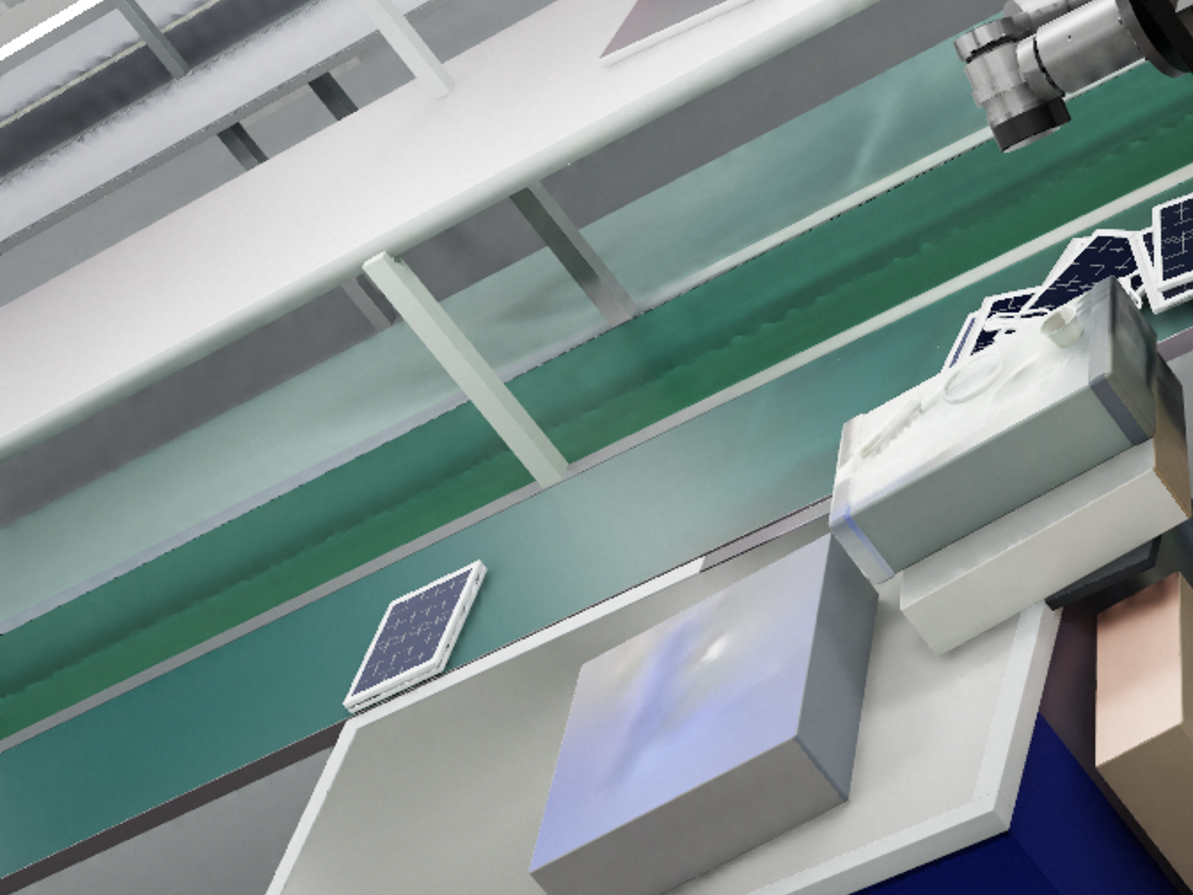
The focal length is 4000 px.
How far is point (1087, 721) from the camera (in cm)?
435.1
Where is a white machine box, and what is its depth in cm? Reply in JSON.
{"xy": [932, 451], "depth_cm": 442.6}
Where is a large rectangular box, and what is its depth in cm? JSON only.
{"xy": [732, 728], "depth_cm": 434.6}
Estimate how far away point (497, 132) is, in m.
5.363
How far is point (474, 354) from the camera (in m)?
5.413
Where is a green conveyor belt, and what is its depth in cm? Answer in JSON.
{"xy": [987, 190], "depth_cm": 537.9}
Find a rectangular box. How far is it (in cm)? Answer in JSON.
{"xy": [948, 578], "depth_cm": 437.9}
